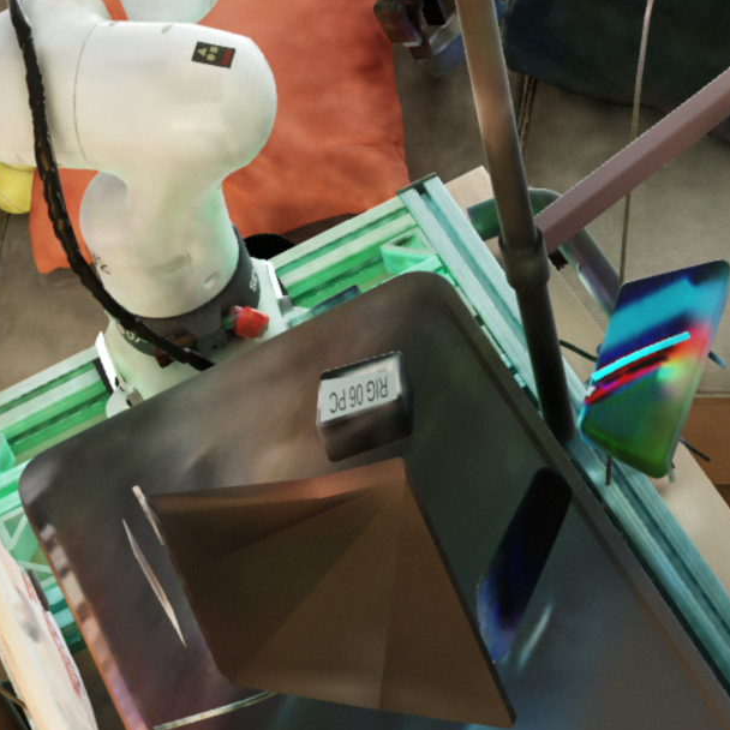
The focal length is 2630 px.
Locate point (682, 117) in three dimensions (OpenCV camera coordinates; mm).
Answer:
(233, -181, 1919)

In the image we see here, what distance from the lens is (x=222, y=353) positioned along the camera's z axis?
205.0 centimetres

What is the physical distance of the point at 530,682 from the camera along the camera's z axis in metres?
1.755

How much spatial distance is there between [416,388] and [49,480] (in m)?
0.276

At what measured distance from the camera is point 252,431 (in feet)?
6.316

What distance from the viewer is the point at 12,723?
1982mm

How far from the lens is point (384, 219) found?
2244 mm

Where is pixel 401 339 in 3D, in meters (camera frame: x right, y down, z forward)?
(0.027, -0.019, 1.951)

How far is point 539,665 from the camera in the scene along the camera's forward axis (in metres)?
1.761

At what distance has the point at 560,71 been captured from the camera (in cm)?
274.4

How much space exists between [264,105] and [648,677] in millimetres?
483

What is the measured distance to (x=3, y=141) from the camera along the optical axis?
74.53 inches

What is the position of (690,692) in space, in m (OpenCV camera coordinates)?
(0.213, 0.213, 1.729)

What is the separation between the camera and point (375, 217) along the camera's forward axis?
224.2 centimetres
